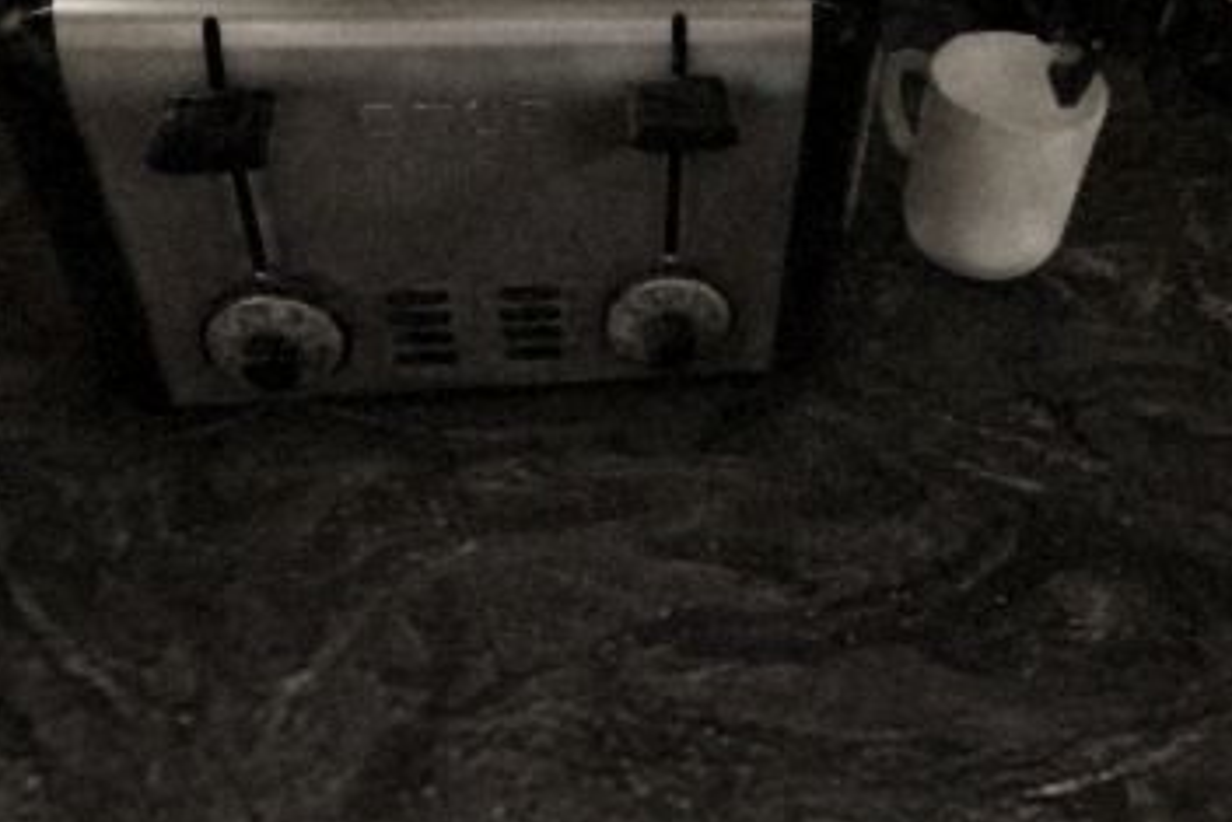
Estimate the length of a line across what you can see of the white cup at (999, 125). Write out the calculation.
Real span ≈ 11.1 cm
Opposite edges: (980, 31), (1030, 269)
Span in the image = √((1030 − 980)² + (269 − 31)²) = 243 px
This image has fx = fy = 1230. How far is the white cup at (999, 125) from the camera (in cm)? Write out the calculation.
Distance = focal length × real span ÷ span in the image = 1230 × 11.1 ÷ 243 = 56.2 cm
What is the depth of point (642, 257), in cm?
44.3
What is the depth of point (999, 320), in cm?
55.0
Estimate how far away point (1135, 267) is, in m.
0.585
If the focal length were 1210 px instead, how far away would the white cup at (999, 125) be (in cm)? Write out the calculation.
Distance = focal length × real span ÷ span in the image = 1210 × 11.1 ÷ 243 = 55.3 cm
